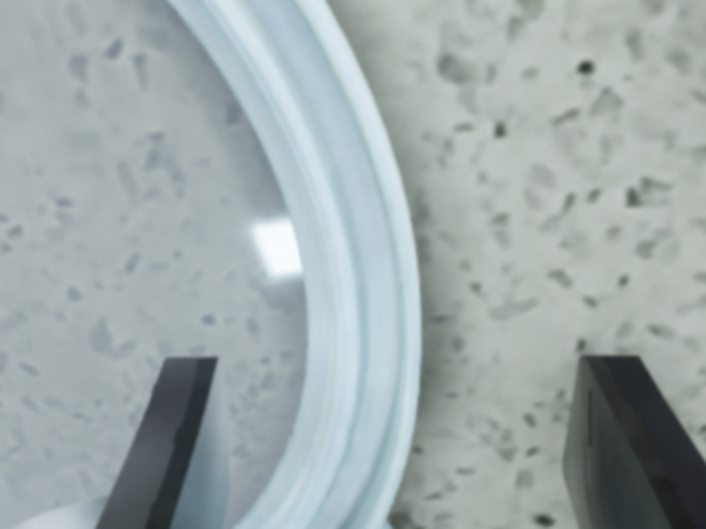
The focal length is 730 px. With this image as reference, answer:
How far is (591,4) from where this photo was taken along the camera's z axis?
0.096 metres

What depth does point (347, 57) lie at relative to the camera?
8.9 centimetres

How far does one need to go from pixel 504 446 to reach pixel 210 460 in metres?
0.060

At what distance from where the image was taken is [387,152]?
94 millimetres

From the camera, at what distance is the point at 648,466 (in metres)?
0.075

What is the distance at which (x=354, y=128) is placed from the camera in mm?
100

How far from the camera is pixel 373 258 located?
0.108 metres

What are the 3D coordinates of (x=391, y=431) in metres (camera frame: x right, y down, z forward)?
(0.006, 0.027, 0.115)

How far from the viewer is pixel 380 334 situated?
0.370ft

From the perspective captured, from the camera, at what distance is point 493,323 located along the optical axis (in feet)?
0.385

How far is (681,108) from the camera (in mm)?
100

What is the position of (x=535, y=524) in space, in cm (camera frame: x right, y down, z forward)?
(3.4, 4.9, 13.4)

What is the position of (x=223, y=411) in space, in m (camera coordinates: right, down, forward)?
(-0.018, 0.020, 0.098)
